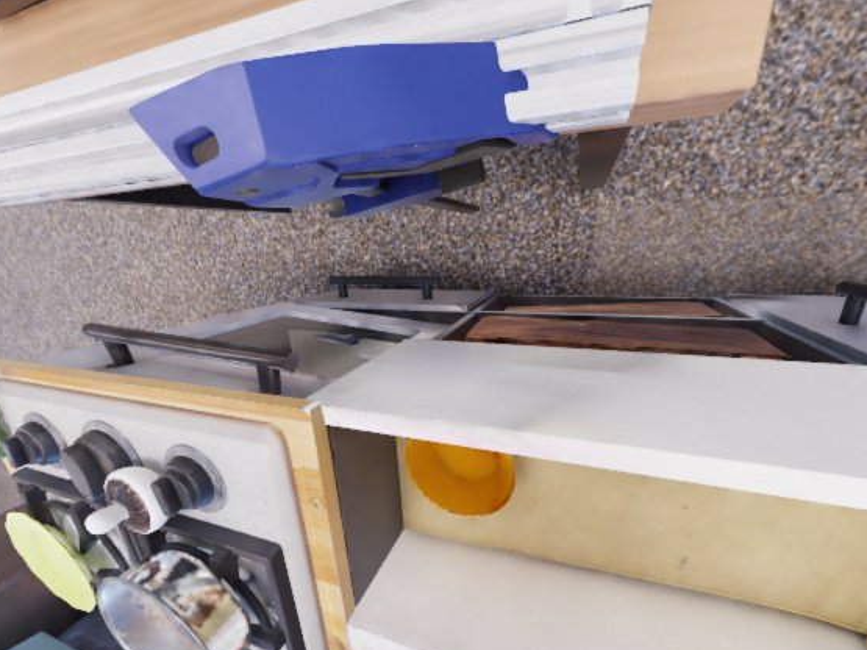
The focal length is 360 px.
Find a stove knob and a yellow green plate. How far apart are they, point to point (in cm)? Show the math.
Stove knob: pixel (97, 447), depth: about 23.3 cm
Yellow green plate: pixel (60, 563), depth: about 29.5 cm
Difference in the image plane: about 13.9 cm
Depth difference = 29.5 - 23.3 = 6.2 cm
Straight-line distance = sqrt(difference in the image plane^2 + depth difference^2) = sqrt(13.9^2 + 6.2^2) = 15.2 cm
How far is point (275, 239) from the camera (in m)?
0.790
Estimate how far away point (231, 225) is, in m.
0.817
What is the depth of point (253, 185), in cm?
10.0
